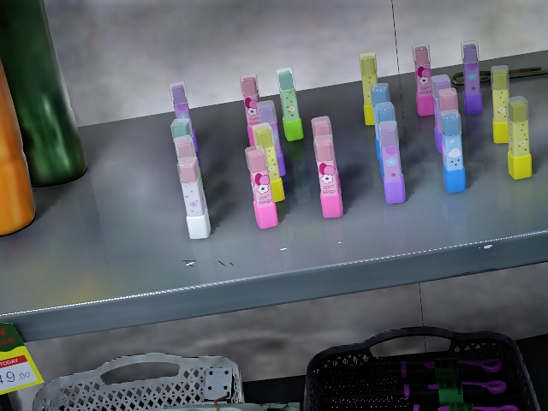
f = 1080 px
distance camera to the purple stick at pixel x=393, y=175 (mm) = 969
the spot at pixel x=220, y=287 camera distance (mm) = 907
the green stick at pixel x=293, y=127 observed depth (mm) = 1122
